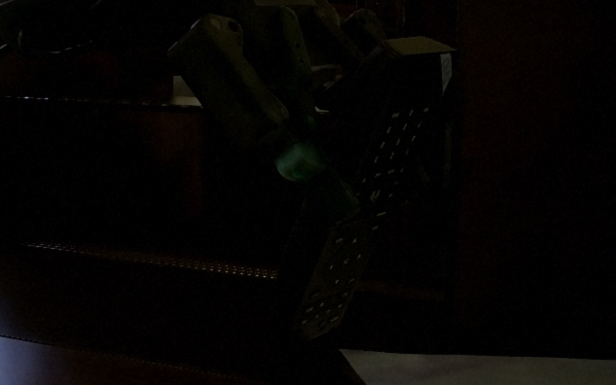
the small cabinet door at pixel <563, 104> / the spot at <551, 101> distance:
12 mm.
camera range to the dark elongated block at pixel <311, 267>:
436 mm.
the small cabinet door at pixel <563, 104> depth beyond the spot at <242, 142>:
225 mm.
excess range of the spot at <143, 232> relative to the spot at <309, 199>:
479 mm.
farther of the spot at <551, 101> and the spot at <112, 117>:
The spot at <112, 117>.
depth to the spot at <352, 324>:
641 mm.
the spot at <238, 85> observed depth:
398 mm.
